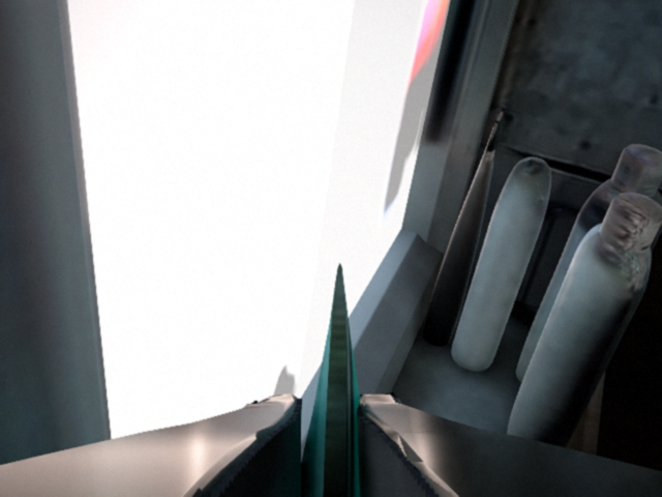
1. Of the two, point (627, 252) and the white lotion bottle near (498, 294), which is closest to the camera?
Point (627, 252)
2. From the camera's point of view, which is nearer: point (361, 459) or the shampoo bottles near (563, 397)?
Point (361, 459)
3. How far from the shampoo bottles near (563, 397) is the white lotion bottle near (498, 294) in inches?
Approximately 3.7 inches
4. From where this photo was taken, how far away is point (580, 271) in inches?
Approximately 16.6 inches
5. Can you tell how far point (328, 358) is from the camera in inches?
Approximately 2.9 inches
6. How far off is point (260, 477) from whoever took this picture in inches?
Approximately 1.9 inches
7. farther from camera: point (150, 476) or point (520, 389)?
Point (520, 389)
